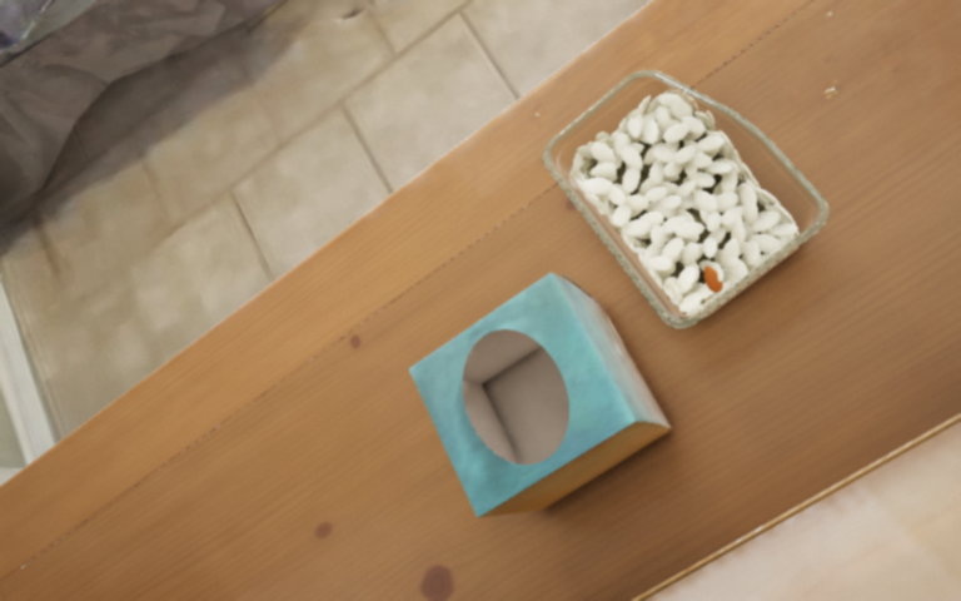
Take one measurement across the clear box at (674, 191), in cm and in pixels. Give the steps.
Physical size ≈ 12.6 cm
Edges: (605, 245), (757, 129)
Size in pixels = √((757 − 605)² + (245 − 129)²) = 191 px
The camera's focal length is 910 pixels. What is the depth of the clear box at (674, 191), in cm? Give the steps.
Depth = focal length × physical size ÷ size in pixels = 910 × 12.6 ÷ 191 = 60.0 cm
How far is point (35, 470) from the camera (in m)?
0.879
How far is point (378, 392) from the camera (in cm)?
75.8
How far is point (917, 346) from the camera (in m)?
0.614
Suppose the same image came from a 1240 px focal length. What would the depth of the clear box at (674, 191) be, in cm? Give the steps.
Depth = focal length × physical size ÷ size in pixels = 1240 × 12.6 ÷ 191 = 81.8 cm
